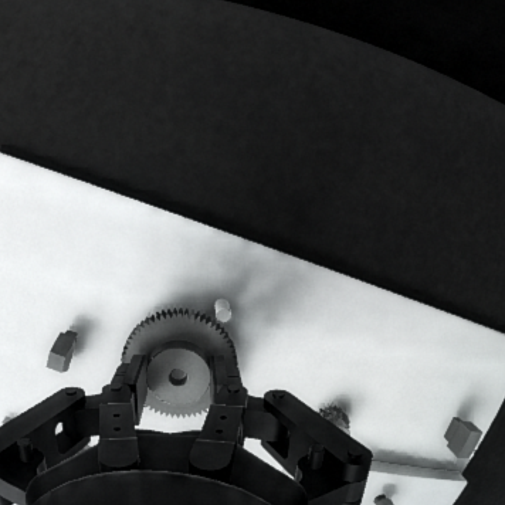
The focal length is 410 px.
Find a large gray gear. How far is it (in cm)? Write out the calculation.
Position in the image: (163, 341)
Opposite edges: (132, 331), (209, 383)
Size in the image = √((209 - 132)² + (383 - 331)²) = 93 px
Actual size ≈ 4.8 cm
Depth = focal length × actual size / size in the image = 410 × 4.8 / 93 = 21.2 cm
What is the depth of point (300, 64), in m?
0.217
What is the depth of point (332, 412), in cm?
22.2
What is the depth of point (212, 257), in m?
0.221
